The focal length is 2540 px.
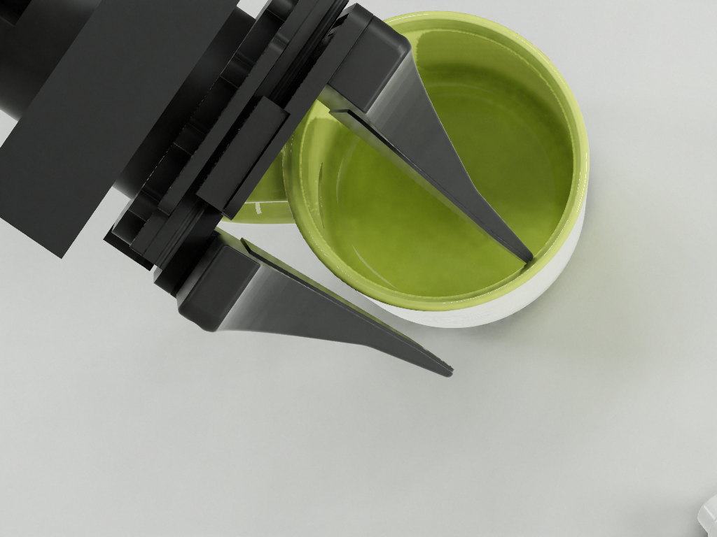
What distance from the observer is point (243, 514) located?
825 millimetres

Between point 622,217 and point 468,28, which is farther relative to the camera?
point 622,217

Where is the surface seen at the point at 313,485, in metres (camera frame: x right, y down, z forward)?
(-0.015, 0.070, 0.816)

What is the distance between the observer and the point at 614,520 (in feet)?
2.488

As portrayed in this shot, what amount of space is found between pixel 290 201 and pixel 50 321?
0.678ft

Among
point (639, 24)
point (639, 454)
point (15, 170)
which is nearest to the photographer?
point (15, 170)

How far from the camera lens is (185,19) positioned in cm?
56.1

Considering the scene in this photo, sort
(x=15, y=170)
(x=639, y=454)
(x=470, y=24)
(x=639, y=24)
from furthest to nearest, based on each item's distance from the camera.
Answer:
(x=639, y=24)
(x=639, y=454)
(x=470, y=24)
(x=15, y=170)

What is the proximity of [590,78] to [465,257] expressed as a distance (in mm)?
76

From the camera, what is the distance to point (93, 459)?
34.02 inches

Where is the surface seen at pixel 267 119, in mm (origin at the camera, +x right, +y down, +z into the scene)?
(-22, -36, 612)

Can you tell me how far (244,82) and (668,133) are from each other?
0.227m

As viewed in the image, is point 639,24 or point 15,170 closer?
point 15,170

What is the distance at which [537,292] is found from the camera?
0.777m

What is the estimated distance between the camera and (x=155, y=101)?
0.562 metres

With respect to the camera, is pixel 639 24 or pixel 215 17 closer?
pixel 215 17

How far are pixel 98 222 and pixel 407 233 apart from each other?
150 millimetres

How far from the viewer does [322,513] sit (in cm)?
81.0

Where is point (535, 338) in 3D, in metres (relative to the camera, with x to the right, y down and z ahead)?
(0.055, 0.022, 0.796)

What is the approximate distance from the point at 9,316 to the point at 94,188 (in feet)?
1.158

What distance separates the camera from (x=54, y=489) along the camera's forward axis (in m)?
0.867

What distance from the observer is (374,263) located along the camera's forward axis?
79.9 centimetres

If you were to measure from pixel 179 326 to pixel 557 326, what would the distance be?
144 mm
